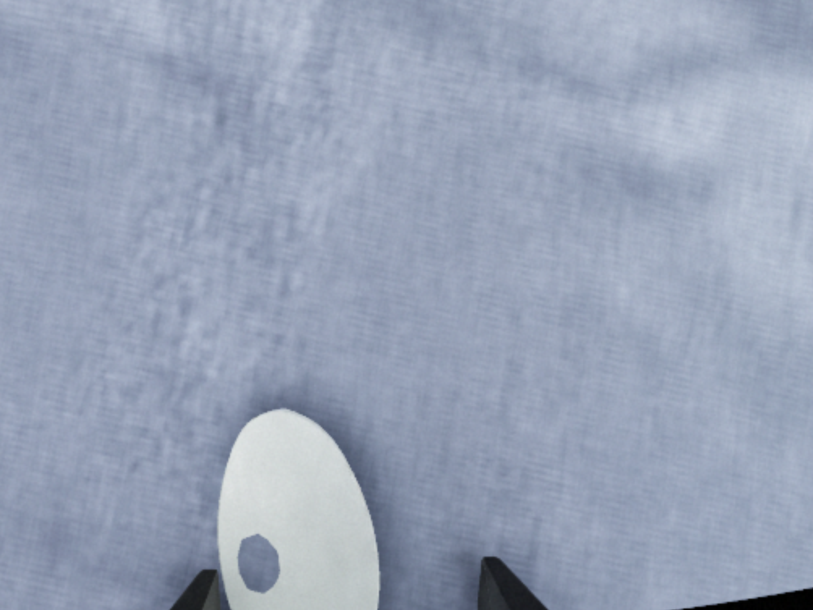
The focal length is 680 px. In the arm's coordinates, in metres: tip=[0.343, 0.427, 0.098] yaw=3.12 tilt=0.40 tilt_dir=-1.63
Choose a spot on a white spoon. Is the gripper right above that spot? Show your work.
White spoon: pixel (297, 470)
Going straight down, the gripper lands at: (348, 580)
Error right in the image ≈ -0.010 m
Error up in the image ≈ 0.023 m
Image right, in the arm's axes = (cos(yaw), sin(yaw)) = (cos(3.12), sin(3.12)) = (-1.000, 0.022)
Image up, in the arm's axes = (-sin(yaw), cos(yaw)) = (-0.022, -1.000)
Move = error right × image right + error up × image up = -0.010 × (-1.000, 0.022) + 0.023 × (-0.022, -1.000) = (0.009, -0.023) m
Goal = tip + move = (0.343, 0.427) + (0.009, -0.023) = (0.352, 0.404) m
Length of the move = √(0.009² + (-0.023)²) = 0.025 m
Lined up (within 0.02 m)? 0.025 ≥ 0.02, so no
